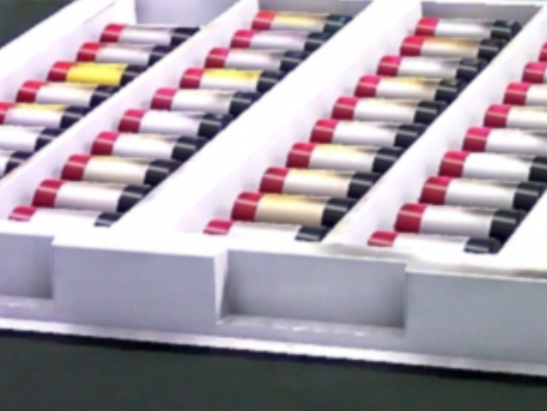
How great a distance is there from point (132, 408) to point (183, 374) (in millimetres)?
23

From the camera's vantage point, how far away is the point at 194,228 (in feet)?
2.356

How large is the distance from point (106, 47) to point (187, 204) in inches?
6.84

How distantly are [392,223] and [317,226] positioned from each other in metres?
0.032

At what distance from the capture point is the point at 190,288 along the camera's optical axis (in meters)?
0.685

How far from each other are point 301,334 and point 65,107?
17.3 cm

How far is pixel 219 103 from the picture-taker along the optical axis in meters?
0.819

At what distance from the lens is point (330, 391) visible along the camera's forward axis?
2.148 feet

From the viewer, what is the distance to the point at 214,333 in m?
0.685

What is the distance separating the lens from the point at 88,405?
2.152 ft

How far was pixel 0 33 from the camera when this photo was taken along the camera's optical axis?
99.0 centimetres

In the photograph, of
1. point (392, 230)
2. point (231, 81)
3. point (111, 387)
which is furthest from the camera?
point (231, 81)

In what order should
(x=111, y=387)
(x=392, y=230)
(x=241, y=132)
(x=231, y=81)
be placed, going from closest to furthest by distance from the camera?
(x=111, y=387) < (x=392, y=230) < (x=241, y=132) < (x=231, y=81)

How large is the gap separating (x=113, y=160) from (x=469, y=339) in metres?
0.151

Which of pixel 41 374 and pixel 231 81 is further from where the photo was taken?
pixel 231 81

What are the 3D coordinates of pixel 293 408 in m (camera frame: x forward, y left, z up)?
(0.646, -0.005, -0.050)

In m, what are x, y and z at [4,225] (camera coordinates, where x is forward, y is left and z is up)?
(0.713, 0.074, -0.005)

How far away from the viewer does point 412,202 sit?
0.744 m

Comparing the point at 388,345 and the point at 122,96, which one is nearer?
the point at 388,345

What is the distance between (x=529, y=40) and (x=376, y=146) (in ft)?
0.330

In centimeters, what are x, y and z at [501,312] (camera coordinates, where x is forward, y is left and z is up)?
(65.5, -5.7, -2.7)

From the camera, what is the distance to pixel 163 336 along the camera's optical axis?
689mm

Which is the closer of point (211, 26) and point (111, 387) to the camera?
point (111, 387)
